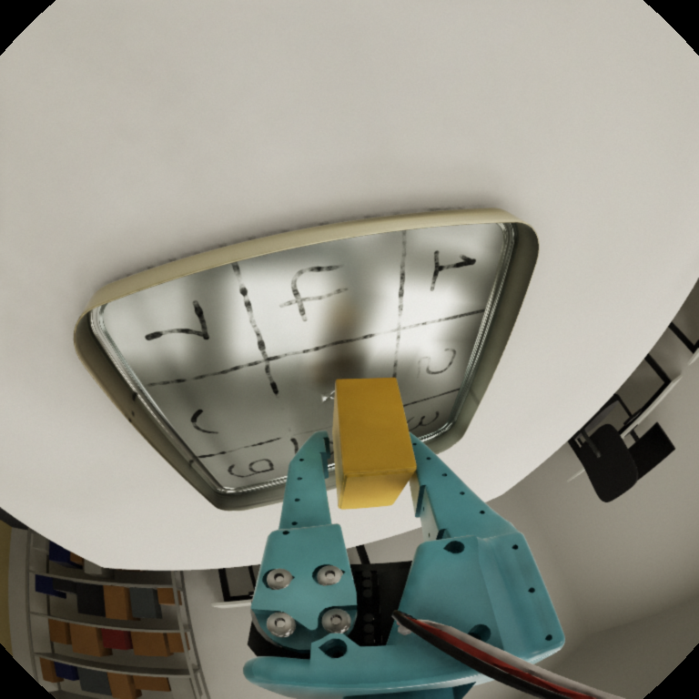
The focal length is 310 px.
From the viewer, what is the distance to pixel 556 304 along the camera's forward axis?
0.532ft

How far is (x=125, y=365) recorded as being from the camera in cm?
10.0

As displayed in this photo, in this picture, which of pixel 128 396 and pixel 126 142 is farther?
pixel 128 396

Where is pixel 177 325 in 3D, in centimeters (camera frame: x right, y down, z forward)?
(-6.0, -0.8, 9.8)

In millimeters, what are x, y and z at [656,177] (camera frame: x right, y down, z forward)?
(197, -110, 110)

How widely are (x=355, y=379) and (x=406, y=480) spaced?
0.042 meters

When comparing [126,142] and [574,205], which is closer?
[126,142]

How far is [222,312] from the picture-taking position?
10.1cm

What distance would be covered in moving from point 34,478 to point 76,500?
43 mm

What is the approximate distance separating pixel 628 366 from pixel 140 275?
55.3cm

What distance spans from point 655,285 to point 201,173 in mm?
372

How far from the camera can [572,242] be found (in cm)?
12.9

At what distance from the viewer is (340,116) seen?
7.0cm

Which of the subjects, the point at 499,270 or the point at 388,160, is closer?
the point at 388,160

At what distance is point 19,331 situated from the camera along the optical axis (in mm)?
73

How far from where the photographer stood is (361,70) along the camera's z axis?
61 mm

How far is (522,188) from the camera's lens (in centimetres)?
10.1
